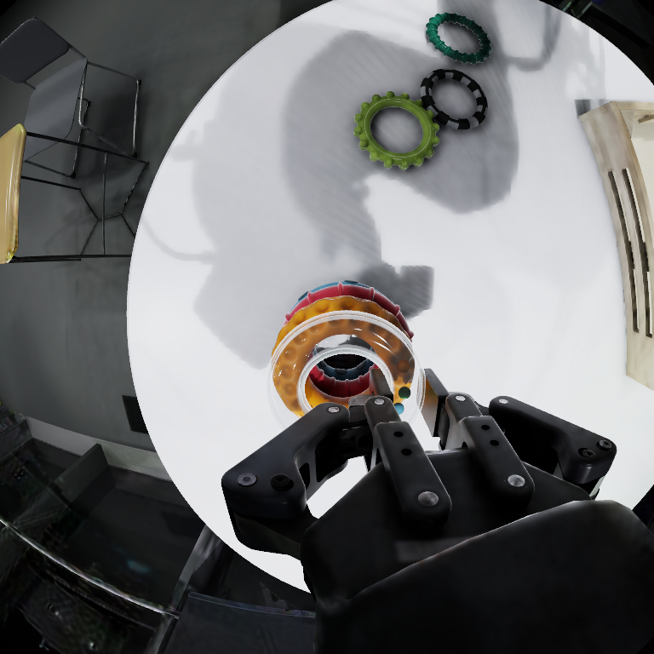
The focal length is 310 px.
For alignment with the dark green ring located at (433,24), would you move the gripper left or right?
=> right
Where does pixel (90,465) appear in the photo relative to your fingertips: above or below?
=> Below
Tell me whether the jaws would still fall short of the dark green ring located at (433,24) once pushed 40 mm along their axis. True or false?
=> True
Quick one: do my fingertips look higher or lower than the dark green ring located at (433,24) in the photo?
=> Lower
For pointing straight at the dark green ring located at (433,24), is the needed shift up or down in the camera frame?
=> up
